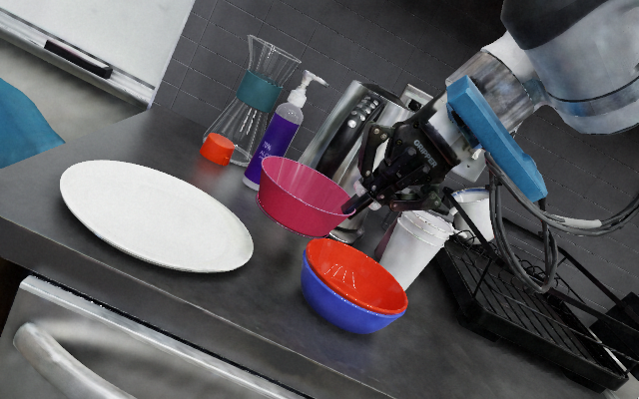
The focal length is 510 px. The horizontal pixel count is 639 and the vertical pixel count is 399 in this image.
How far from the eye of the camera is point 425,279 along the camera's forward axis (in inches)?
34.48

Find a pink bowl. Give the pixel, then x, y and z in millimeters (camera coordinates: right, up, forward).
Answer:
(310, 195), at (-12, 6, 628)

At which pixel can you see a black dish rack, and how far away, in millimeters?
[479, 283], 741 millimeters

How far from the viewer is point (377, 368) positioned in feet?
1.795

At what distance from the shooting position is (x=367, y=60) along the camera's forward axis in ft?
3.277

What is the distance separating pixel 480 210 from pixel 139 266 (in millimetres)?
691

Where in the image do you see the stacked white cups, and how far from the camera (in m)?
(404, 245), 0.742 m

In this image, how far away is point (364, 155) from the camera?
549mm

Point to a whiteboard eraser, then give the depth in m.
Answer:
[97, 68], 1.109 m

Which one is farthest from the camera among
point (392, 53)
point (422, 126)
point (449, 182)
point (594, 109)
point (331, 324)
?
point (449, 182)

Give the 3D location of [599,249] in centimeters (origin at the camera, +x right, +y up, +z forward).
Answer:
(61.4, -11.0, 111.6)

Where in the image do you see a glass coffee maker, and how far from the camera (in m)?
[251,129], 0.914 m

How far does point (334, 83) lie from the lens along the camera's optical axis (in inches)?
39.90

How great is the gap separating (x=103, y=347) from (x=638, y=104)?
52.8cm

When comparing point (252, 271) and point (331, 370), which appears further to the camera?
point (252, 271)

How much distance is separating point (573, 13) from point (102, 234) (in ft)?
1.451

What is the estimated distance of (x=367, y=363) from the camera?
546mm

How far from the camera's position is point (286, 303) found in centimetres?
57.3

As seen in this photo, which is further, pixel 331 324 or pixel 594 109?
pixel 331 324

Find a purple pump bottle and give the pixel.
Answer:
[280,144]

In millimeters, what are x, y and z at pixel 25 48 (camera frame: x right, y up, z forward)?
(-625, 321, 1082)

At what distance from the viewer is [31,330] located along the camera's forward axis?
47.3 centimetres

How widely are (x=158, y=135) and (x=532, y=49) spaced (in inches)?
24.70
